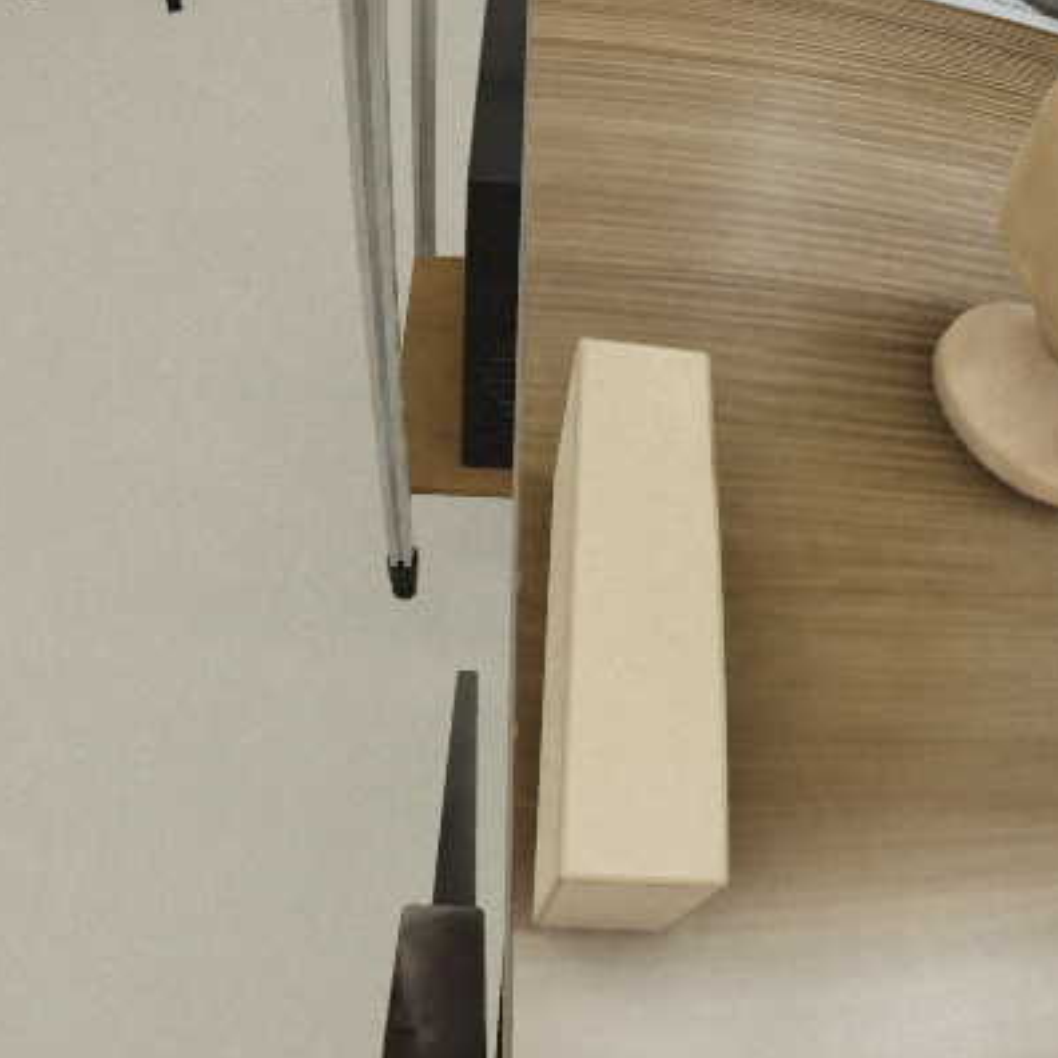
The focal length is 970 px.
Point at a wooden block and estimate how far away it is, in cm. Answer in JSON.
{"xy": [661, 645], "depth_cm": 9.0}
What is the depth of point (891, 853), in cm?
11.1
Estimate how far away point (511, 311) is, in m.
0.628
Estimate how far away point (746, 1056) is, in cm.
9.8
